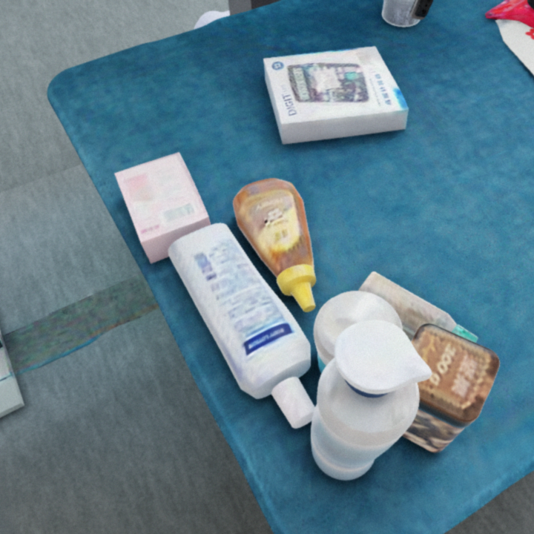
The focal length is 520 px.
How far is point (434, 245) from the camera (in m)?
0.548
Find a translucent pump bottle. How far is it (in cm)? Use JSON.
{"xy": [346, 435], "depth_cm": 29.3}
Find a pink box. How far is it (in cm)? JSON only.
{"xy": [157, 211], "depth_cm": 51.2}
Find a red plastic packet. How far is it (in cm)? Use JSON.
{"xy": [505, 10], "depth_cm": 76.8}
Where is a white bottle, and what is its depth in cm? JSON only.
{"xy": [237, 324], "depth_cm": 44.6}
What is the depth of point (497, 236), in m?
0.557
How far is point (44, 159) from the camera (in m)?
1.613
